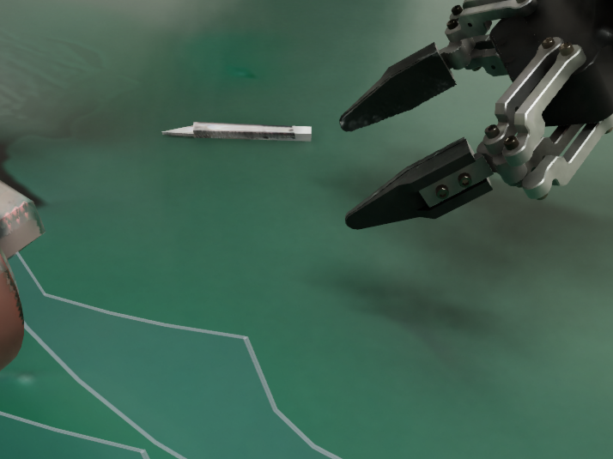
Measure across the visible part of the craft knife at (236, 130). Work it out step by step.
Actual size ≈ 7.9 cm
Edges: (175, 129), (311, 133)
Size in pixels = √((311 − 175)² + (133 − 129)²) = 136 px
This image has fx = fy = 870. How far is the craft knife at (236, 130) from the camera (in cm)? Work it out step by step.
Distance from the camera = focal length × actual size ÷ size in pixels = 870 × 7.9 ÷ 136 = 50.5 cm
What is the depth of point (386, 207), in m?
0.351
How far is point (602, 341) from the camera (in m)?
0.365
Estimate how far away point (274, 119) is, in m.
0.523
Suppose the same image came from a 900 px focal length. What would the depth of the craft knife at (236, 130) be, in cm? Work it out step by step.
Distance from the camera = focal length × actual size ÷ size in pixels = 900 × 7.9 ÷ 136 = 52.3 cm
